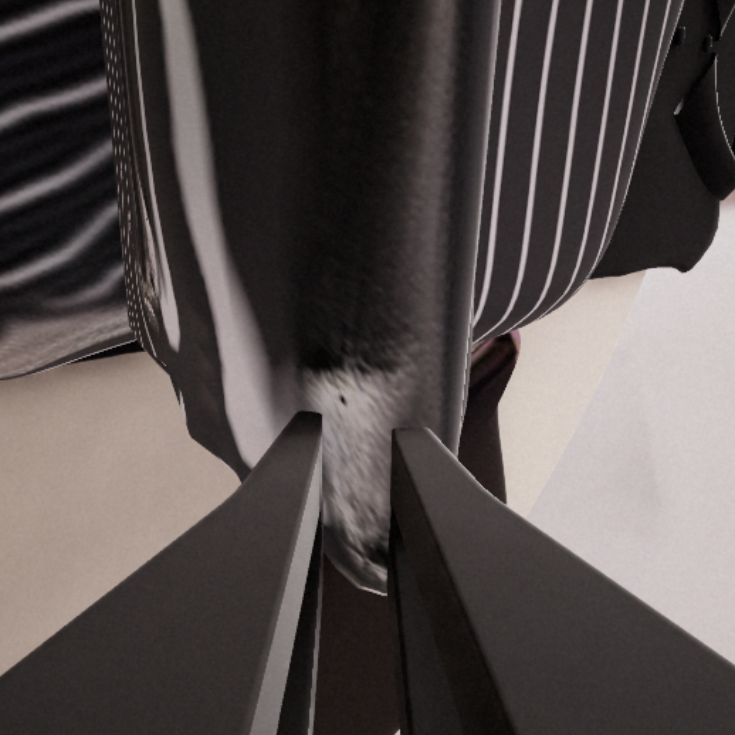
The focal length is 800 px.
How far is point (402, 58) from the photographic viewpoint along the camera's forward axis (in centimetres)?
8.6

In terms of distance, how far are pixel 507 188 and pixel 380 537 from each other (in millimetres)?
150

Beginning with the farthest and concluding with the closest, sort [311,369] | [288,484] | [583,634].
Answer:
1. [311,369]
2. [288,484]
3. [583,634]

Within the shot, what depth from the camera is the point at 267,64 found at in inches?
3.44

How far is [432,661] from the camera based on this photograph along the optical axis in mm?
94

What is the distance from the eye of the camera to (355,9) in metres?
0.083

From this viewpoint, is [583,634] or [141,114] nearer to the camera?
[583,634]

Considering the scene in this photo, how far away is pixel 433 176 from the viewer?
9.2 centimetres

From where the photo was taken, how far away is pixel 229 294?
0.104 metres

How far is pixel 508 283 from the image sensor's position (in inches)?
9.64

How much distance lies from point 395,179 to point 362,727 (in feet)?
1.145

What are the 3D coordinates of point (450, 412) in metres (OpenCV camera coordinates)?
(0.011, 0.006, 0.104)

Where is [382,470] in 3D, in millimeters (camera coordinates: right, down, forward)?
(2, 13, 102)

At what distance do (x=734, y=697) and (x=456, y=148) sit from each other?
6.5 cm

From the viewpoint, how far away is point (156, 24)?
0.315 feet

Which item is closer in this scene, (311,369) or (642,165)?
(311,369)

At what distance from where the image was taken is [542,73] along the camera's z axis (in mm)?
229

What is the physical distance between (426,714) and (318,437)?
0.034m

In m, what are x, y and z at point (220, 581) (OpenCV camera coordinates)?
(-0.011, 0.016, 0.060)

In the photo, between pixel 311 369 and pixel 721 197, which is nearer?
pixel 311 369

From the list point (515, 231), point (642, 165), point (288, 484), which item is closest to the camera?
point (288, 484)

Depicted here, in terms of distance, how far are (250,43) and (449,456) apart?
0.050 m

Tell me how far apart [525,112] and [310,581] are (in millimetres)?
170
